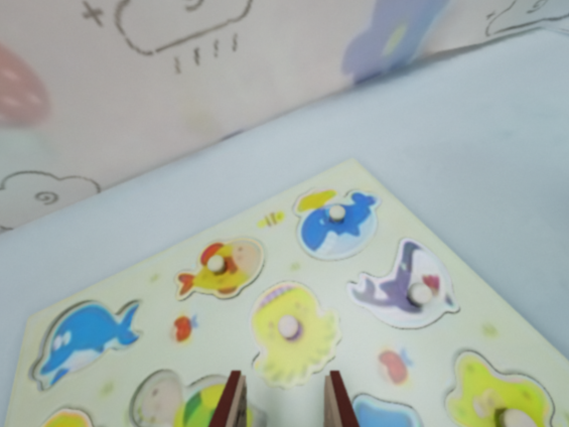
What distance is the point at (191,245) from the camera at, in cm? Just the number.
19.3
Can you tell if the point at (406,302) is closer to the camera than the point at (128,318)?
Yes
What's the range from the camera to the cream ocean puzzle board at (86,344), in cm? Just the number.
16.6
